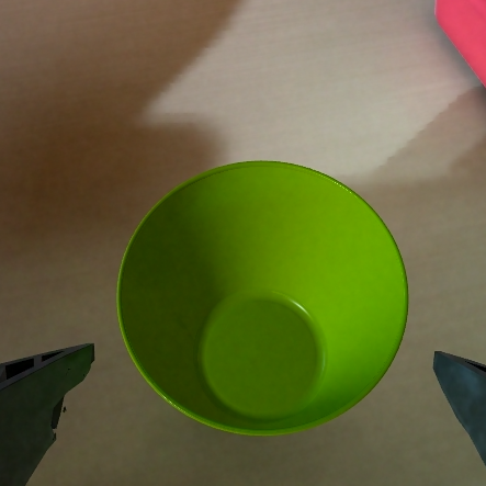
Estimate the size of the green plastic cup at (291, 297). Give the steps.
Real size ~ 7.9 cm
Opposite edges: (117, 297), (407, 297)
Size in pixels = 407 - 117 = 290 px
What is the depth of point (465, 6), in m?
0.250
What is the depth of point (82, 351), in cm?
11.0
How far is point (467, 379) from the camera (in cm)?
9.9
